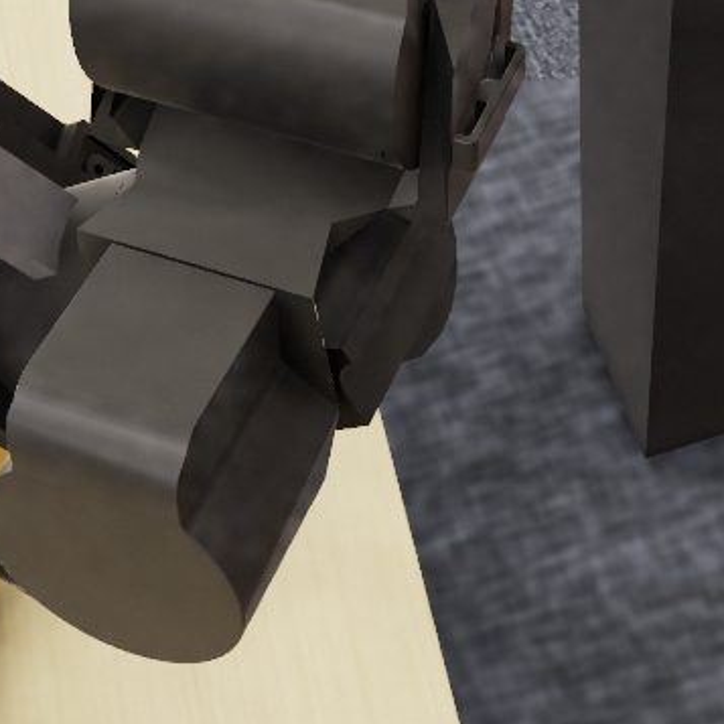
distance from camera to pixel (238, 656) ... 600 millimetres
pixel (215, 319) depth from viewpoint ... 340 millimetres
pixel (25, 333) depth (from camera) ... 429 millimetres
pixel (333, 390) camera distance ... 365 millimetres
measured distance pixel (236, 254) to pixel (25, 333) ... 98 millimetres
